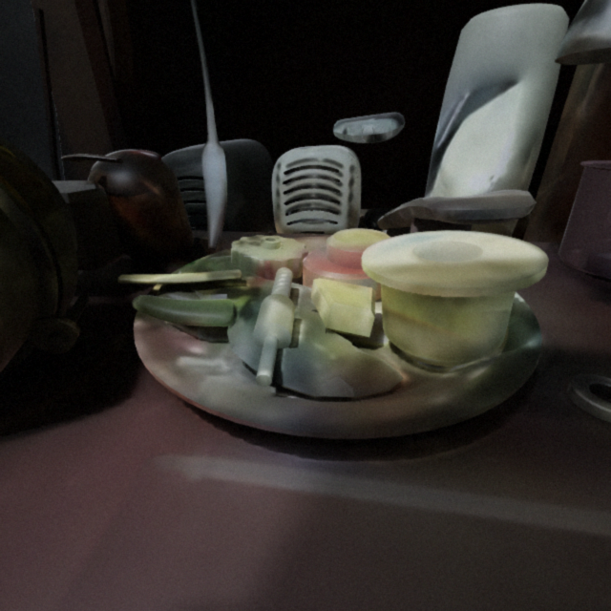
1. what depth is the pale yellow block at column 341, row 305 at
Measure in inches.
5.1
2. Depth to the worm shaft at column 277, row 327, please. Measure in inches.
4.6
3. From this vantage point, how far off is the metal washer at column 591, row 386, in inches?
4.6
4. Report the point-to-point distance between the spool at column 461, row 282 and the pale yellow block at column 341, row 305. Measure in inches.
1.8
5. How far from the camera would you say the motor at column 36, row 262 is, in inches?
4.1
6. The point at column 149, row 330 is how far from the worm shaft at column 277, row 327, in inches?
2.1
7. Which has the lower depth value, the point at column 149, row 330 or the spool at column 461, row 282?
spool at column 461, row 282
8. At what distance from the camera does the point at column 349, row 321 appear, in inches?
5.2
